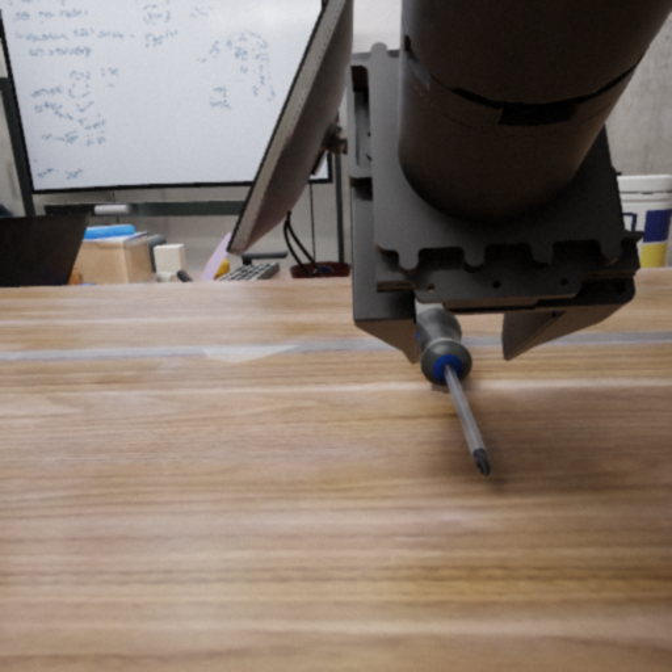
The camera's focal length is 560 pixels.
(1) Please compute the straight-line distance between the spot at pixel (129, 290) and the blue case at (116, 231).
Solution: 737 mm
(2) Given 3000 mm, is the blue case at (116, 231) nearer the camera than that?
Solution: yes
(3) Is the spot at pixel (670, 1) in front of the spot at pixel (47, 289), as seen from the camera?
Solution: yes
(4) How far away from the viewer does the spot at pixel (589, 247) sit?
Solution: 172 mm
